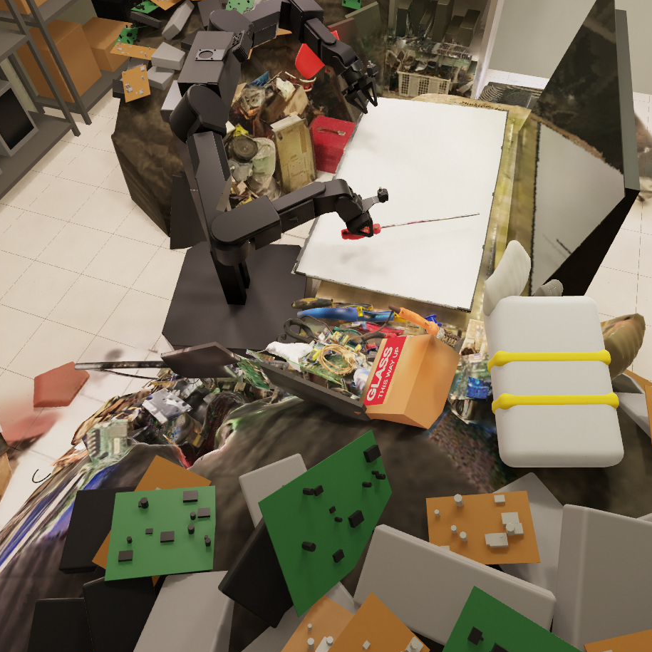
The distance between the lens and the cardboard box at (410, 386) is 1.0 meters.
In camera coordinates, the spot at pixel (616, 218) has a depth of 1.1 meters.
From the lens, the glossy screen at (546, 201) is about 1.3 meters away.
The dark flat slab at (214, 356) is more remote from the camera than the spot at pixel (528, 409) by 0.3 meters.
